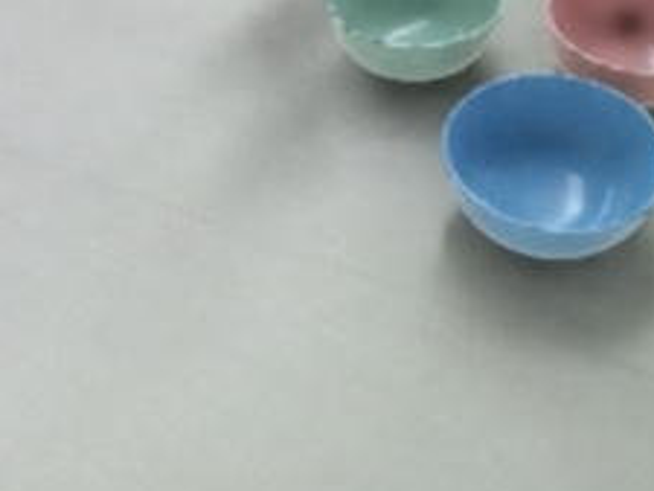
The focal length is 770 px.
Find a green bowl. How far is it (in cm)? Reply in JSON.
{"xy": [417, 33], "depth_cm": 61.7}
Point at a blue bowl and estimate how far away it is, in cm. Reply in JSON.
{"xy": [530, 161], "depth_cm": 50.9}
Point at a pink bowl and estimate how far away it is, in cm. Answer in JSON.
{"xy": [652, 59], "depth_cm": 58.8}
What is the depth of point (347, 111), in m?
0.56
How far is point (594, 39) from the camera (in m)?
0.60
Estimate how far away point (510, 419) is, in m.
0.39
